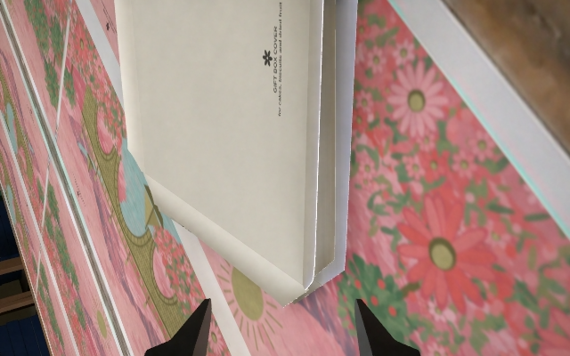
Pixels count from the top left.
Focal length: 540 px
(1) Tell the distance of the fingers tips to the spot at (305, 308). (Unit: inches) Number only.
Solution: 3.2
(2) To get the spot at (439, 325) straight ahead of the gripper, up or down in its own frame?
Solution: down
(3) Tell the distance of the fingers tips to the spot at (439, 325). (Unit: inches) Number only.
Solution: 2.2
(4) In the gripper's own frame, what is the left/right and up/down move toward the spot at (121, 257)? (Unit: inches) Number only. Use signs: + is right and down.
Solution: [-5.8, 5.8]
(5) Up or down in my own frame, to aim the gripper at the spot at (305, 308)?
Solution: down
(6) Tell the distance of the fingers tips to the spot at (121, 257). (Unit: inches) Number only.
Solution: 13.6
